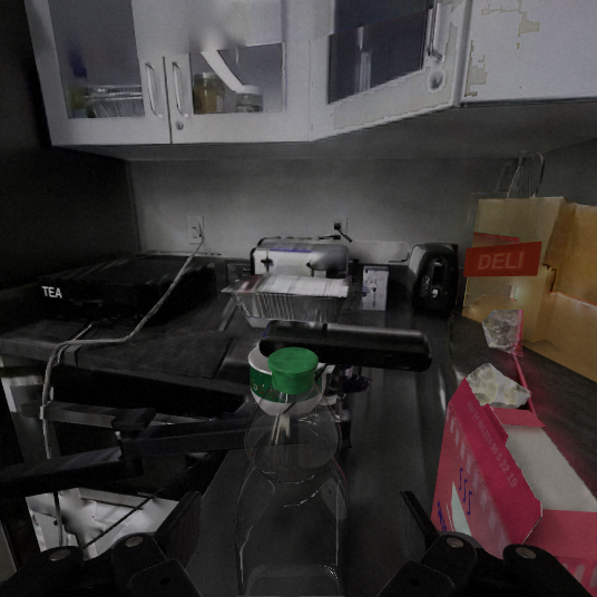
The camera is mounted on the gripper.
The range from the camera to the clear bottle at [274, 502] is 7.8 in.
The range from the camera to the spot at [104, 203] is 45.8 in.
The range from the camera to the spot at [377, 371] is 24.9 in.
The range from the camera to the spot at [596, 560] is 6.0 in.
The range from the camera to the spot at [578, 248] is 26.7 in.
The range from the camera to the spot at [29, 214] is 35.2 in.
